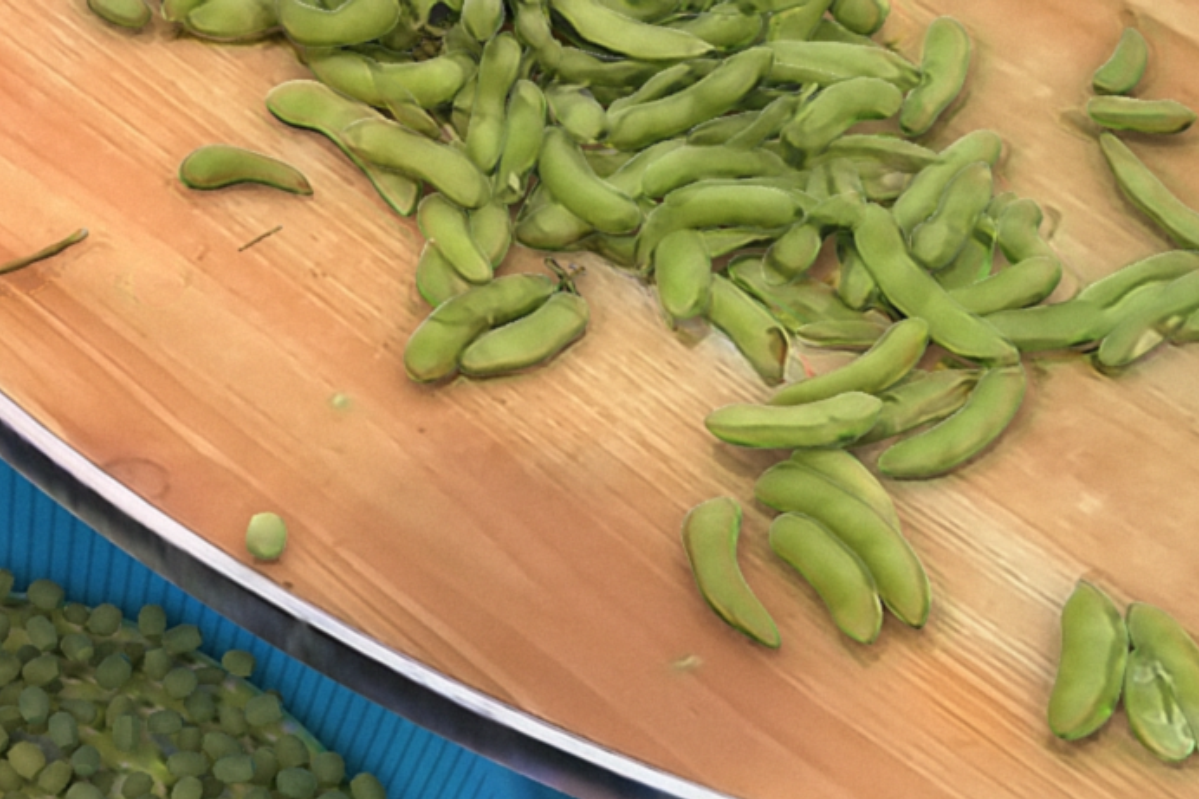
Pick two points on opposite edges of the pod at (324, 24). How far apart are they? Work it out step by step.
Real span ≈ 3.3 cm
Endpoints: (280, 24), (394, 24)
Span in pixels = 394 - 280 = 114 px
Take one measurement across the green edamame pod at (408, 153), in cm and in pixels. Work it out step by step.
Real span ≈ 4.6 cm
Endpoints: (348, 125), (491, 194)
Span in pixels = sqrt((491 - 348)^2 + (194 - 125)^2) = 159 px
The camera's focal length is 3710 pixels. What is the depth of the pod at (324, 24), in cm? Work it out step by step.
Distance = focal length * real span / span in pixels = 3710 * 3.3 / 114 = 107.4 cm
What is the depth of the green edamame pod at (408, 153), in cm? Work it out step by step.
Distance = focal length * real span / span in pixels = 3710 * 4.6 / 159 = 107.3 cm
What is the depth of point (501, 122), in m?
1.048
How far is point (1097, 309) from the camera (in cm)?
103.5
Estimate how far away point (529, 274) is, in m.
1.026
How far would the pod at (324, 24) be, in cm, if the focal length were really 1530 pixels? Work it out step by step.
Distance = focal length * real span / span in pixels = 1530 * 3.3 / 114 = 44.3 cm
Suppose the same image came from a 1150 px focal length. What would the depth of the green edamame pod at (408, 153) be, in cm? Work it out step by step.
Distance = focal length * real span / span in pixels = 1150 * 4.6 / 159 = 33.3 cm
